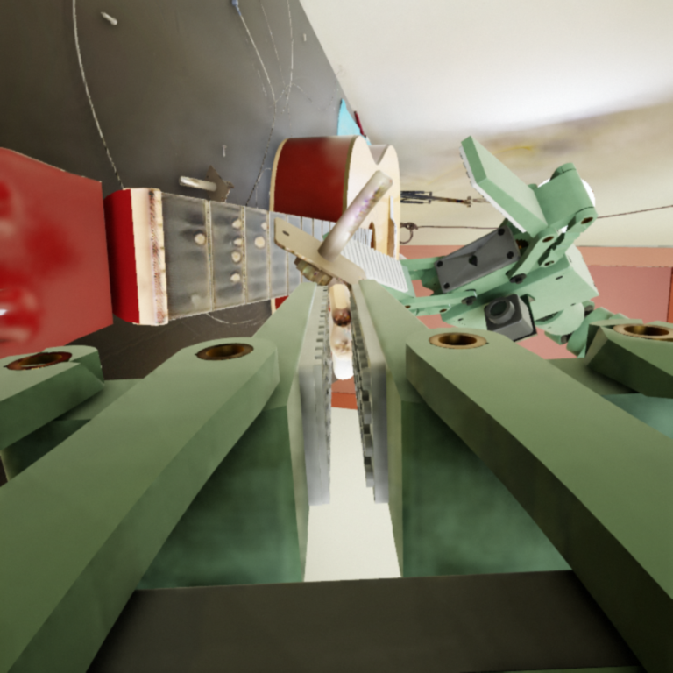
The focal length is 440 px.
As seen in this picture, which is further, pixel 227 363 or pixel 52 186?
pixel 52 186

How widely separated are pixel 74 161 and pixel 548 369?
0.27 metres

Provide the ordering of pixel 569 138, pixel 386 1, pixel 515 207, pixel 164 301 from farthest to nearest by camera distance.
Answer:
pixel 569 138
pixel 386 1
pixel 515 207
pixel 164 301

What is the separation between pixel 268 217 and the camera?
24.9cm

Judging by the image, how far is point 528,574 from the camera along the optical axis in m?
0.02

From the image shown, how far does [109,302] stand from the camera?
153 millimetres

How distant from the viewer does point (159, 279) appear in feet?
0.52

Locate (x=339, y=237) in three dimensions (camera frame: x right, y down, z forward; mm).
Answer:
(1, -29, 127)

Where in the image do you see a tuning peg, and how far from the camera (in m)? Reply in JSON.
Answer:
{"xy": [340, 271], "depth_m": 0.131}

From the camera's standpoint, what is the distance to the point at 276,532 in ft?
0.15

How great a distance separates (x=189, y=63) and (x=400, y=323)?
348 mm

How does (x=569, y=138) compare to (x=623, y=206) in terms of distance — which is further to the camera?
(x=623, y=206)

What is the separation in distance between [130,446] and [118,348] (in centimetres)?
27.9

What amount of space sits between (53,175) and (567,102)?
873 millimetres

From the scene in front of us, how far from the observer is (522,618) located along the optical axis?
0.02 m

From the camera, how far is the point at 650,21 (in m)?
0.55

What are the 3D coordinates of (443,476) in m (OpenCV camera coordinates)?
(0.011, 0.014, 0.045)

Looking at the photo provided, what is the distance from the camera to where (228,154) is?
0.39 m
